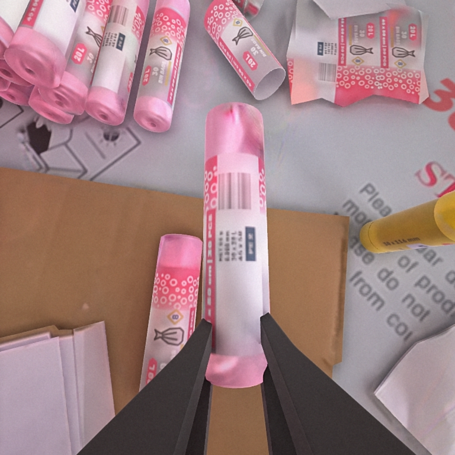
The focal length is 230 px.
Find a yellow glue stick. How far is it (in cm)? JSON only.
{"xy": [425, 230], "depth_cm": 11.9}
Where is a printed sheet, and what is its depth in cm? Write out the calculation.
Pixel: (325, 64)
Edges: (287, 52), (424, 57)
Size in pixels = √((424 − 287)² + (57 − 52)²) = 137 px
True size ≈ 11.4 cm
Distance from the camera = focal length × true size ÷ size in pixels = 230 × 11.4 ÷ 137 = 19.1 cm
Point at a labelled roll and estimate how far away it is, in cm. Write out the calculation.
Pixel: (225, 258)
Edges: (235, 102), (235, 388)
Size in pixels = 388 − 102 = 286 px
True size ≈ 11.7 cm
Distance from the camera = focal length × true size ÷ size in pixels = 230 × 11.7 ÷ 286 = 9.4 cm
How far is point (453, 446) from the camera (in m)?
0.14
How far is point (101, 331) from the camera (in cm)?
16.3
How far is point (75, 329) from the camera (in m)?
0.16
